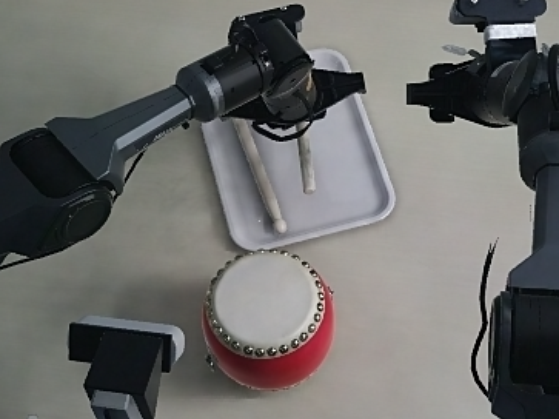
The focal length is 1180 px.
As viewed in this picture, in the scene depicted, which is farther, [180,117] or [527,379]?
[180,117]

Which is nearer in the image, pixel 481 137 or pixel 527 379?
pixel 527 379

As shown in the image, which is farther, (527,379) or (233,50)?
(233,50)

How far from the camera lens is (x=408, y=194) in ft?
4.523

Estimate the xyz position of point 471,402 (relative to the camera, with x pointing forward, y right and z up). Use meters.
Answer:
(1.238, 0.202, -0.203)

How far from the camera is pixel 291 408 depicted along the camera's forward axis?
4.101 feet

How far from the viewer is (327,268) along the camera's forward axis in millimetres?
1335

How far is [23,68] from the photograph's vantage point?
1.520 metres

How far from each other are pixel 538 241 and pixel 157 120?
405 millimetres

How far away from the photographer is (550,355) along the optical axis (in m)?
0.757

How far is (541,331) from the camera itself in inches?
29.87

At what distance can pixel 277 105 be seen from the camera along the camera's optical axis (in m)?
1.240

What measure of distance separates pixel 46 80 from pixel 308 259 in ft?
1.399

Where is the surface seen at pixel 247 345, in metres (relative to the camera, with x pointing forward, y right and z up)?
(1.179, -0.032, -0.136)

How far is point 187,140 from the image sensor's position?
4.732ft

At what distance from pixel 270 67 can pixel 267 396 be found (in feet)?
1.179

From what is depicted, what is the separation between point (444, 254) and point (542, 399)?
1.886ft
